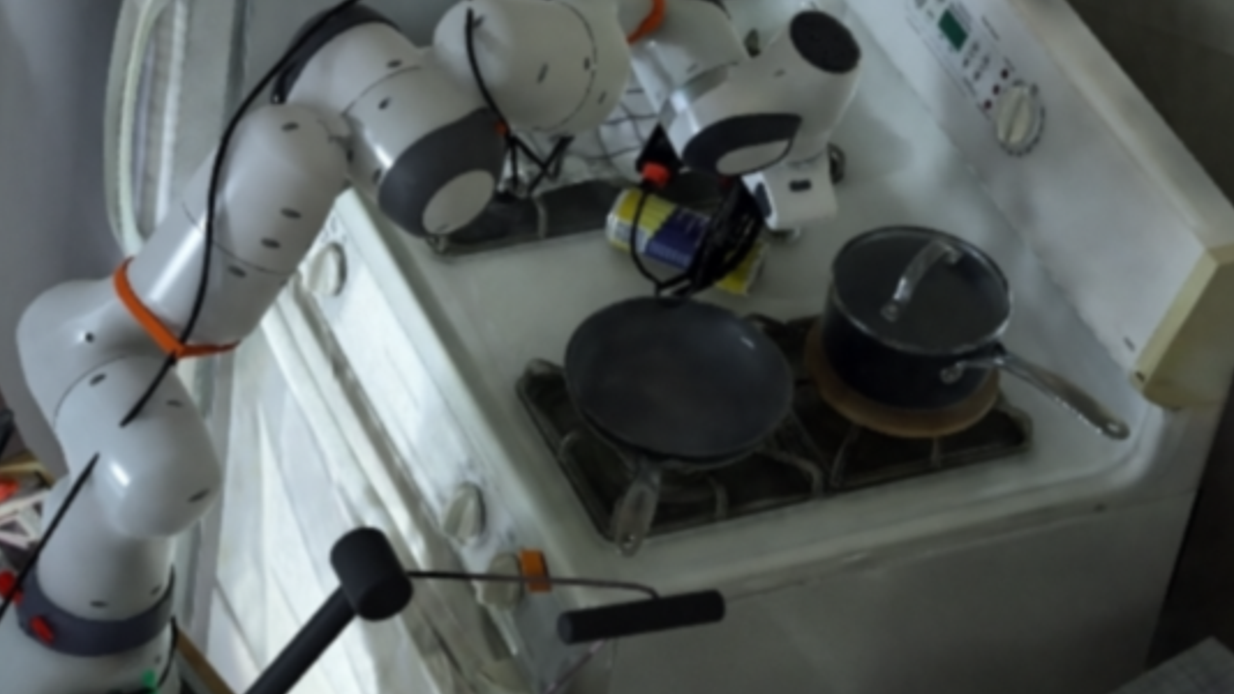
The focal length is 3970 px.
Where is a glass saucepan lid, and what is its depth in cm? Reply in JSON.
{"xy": [909, 301], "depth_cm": 356.1}
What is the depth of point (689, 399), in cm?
357.6
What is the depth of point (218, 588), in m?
4.34
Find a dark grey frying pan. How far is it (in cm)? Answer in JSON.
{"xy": [662, 380], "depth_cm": 358.9}
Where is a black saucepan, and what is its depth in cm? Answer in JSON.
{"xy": [860, 371], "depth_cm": 356.8}
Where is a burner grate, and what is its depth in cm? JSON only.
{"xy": [528, 408], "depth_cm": 358.9}
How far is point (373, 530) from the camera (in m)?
3.03
